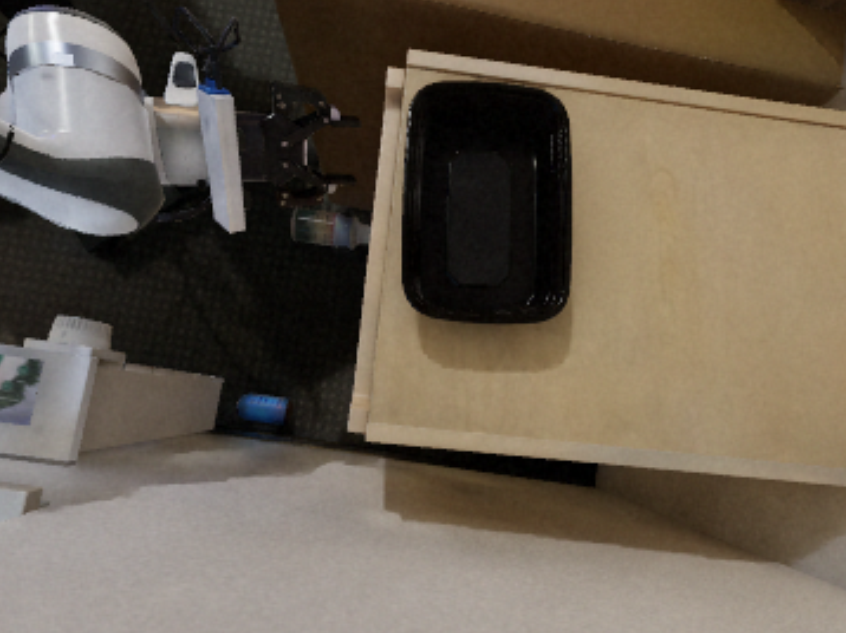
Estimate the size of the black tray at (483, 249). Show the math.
Actual size ≈ 22.4 cm
Opposite edges: (486, 82), (486, 322)
Size in pixels = 322 - 82 = 240 px
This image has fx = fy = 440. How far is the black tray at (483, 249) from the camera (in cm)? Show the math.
Distance from the camera = focal length · actual size / size in pixels = 440 · 22.4 / 240 = 41.1 cm
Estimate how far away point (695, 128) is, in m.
0.462
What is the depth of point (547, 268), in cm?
41.3
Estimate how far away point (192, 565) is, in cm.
29.6
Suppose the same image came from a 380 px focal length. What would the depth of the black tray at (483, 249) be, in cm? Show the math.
Distance from the camera = focal length · actual size / size in pixels = 380 · 22.4 / 240 = 35.5 cm
